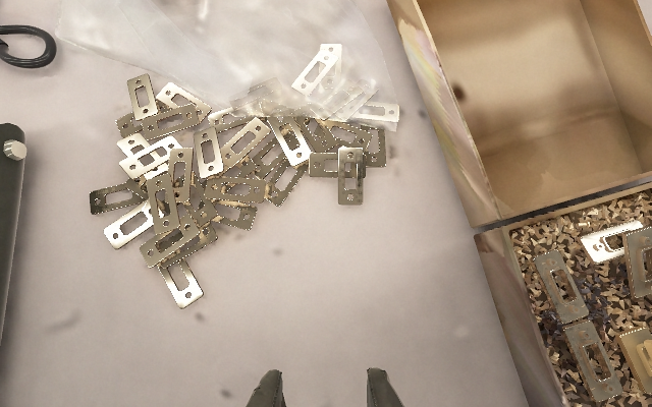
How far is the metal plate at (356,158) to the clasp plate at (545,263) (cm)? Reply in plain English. The metal plate at (356,158) and the clasp plate at (545,263) sit about 12.6 centimeters from each other.
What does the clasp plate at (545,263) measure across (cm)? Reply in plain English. Edge to edge, the clasp plate at (545,263) spans 1.8 centimeters.
